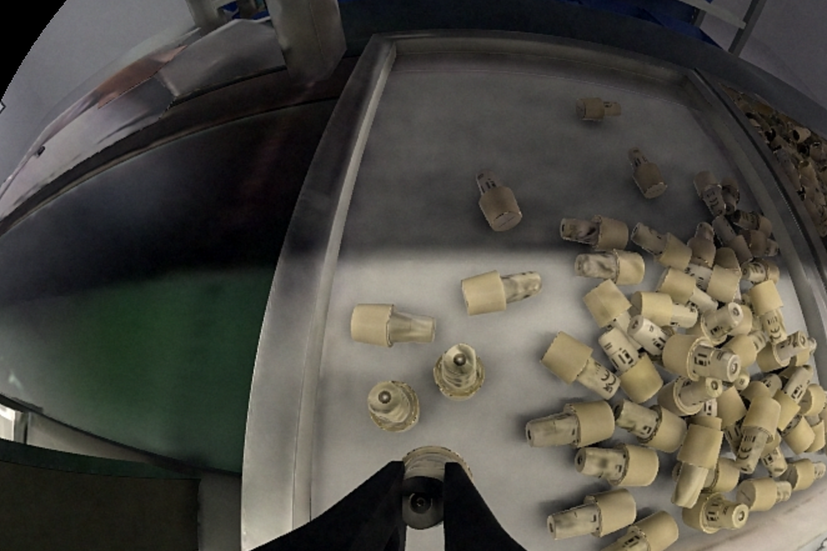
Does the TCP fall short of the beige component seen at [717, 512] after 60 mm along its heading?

Nope

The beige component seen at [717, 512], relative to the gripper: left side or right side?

Looks like right.

